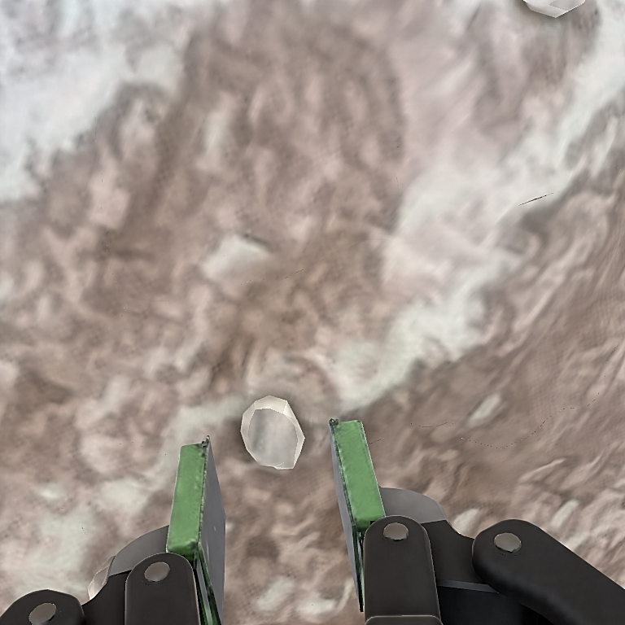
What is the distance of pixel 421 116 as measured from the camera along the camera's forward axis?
0.495 ft

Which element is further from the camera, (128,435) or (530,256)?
(128,435)

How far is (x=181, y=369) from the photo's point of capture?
173 millimetres

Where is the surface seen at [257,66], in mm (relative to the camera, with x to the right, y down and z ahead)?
(-12, -54, 142)

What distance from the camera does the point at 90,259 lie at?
0.153 metres

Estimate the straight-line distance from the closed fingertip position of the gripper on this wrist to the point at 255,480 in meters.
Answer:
0.029

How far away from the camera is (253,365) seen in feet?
0.585

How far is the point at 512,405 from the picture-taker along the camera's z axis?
192 mm

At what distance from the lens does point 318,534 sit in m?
0.207

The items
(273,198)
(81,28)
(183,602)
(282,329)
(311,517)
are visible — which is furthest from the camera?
(311,517)

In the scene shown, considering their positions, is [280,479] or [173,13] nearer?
[173,13]

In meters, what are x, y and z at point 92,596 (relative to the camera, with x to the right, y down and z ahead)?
(-0.063, 0.082, 0.186)

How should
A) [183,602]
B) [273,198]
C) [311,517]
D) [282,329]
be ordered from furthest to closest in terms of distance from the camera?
[311,517] → [282,329] → [273,198] → [183,602]

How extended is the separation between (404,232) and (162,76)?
0.070m

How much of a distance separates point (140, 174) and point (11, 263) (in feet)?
0.122

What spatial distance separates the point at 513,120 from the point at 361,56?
3.7 centimetres

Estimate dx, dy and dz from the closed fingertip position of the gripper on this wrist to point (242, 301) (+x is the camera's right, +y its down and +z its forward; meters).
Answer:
(-0.009, -0.041, 0.007)

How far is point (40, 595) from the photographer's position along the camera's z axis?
11.2 centimetres

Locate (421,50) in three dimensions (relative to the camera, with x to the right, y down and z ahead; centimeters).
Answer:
(2.4, -5.7, 14.0)

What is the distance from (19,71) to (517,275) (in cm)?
12.2

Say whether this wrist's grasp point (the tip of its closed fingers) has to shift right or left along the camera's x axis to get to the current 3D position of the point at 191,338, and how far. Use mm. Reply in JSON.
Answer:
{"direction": "left", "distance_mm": 23}

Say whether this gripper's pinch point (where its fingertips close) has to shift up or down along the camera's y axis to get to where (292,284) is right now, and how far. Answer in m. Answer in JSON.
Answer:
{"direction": "up", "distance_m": 0.046}

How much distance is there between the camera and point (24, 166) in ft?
0.458

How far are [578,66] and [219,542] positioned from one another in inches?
5.27

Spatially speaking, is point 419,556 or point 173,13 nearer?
point 419,556

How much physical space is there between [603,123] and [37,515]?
18.0 cm

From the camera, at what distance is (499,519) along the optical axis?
0.772 ft
